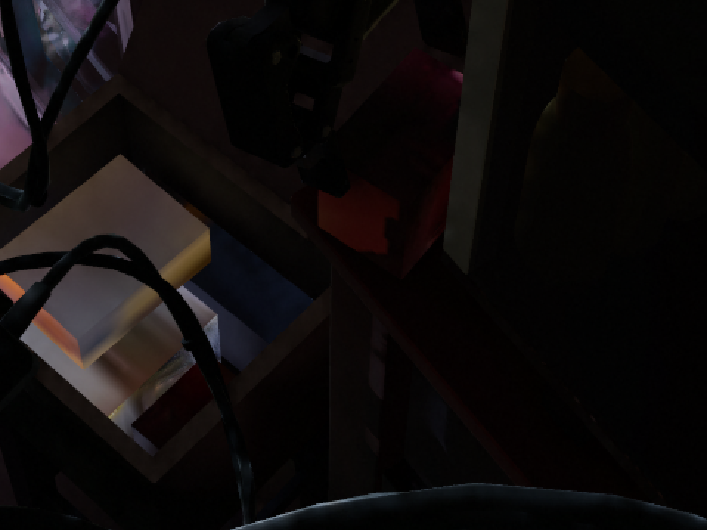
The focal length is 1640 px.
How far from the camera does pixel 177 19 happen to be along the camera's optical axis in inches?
43.53

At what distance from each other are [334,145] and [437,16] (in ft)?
0.288

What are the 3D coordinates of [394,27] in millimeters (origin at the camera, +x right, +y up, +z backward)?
(26, 147, -1012)

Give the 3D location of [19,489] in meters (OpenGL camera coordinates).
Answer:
(-0.276, -0.185, -1.352)

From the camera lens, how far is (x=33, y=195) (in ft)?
2.116

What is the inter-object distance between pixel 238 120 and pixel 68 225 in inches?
19.86

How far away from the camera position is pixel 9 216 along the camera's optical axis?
115.1 centimetres

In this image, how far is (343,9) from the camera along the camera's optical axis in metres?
0.620

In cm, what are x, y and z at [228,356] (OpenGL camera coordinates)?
(-9.2, -6.7, -120.4)

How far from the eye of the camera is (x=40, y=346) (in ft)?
3.615

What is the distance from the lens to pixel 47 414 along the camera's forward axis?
1071 mm

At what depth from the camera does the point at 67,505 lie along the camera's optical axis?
134.0 centimetres

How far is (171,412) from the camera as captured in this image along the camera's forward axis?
111.4cm

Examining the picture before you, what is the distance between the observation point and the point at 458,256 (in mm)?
677

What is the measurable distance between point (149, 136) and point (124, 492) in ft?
0.885
